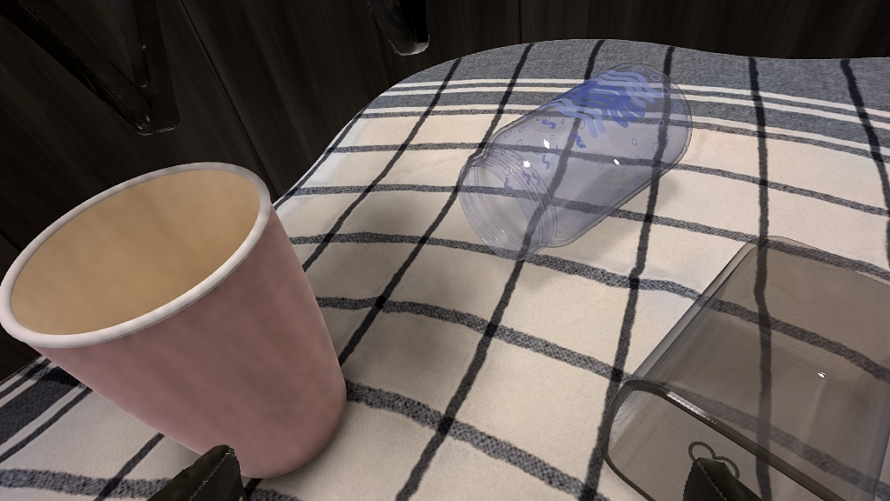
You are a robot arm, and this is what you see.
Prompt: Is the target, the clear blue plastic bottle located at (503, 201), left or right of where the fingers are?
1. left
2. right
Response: 2. right

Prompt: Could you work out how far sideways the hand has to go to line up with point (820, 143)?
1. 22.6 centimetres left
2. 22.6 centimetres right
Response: 2. 22.6 centimetres right

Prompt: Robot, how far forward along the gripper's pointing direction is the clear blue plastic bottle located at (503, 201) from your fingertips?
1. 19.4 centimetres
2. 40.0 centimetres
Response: 1. 19.4 centimetres

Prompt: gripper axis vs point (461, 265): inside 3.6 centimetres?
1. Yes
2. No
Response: 2. No

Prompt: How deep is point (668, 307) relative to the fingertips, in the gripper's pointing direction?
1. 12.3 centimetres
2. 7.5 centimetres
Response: 1. 12.3 centimetres

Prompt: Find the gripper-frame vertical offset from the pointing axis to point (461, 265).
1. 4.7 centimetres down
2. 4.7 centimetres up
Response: 1. 4.7 centimetres down

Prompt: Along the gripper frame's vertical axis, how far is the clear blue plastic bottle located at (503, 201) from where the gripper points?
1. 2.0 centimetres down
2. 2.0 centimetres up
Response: 1. 2.0 centimetres down

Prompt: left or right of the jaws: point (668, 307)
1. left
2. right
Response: 2. right

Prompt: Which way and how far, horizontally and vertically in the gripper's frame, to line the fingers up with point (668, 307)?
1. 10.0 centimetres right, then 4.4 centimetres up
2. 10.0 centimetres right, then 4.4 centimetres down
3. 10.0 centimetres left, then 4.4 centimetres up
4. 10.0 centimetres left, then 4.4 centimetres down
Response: 2. 10.0 centimetres right, then 4.4 centimetres down

